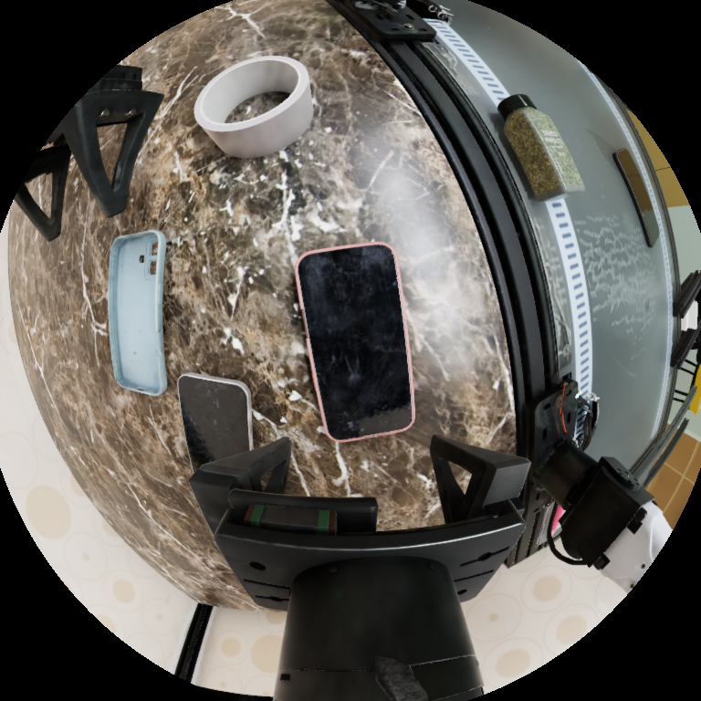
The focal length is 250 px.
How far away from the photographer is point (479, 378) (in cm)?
20.6

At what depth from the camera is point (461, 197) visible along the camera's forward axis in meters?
0.171

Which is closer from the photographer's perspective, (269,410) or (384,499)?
(269,410)

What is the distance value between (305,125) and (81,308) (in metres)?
0.306

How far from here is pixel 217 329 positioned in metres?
0.187

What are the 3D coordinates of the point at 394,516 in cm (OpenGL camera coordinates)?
(4.9, -18.3, -23.8)

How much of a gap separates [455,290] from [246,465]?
186mm

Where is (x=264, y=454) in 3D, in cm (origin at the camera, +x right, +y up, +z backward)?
(-4.2, -5.0, -11.2)

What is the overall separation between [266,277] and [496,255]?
0.628ft

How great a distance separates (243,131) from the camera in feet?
0.388

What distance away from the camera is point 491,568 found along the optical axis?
0.200 feet

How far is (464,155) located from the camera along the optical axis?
0.538ft

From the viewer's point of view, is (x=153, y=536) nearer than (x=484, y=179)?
No

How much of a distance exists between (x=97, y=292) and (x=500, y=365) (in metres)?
0.416

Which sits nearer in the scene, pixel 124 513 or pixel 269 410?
pixel 269 410

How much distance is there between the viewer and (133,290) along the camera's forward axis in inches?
6.76

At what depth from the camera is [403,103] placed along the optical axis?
0.488 ft
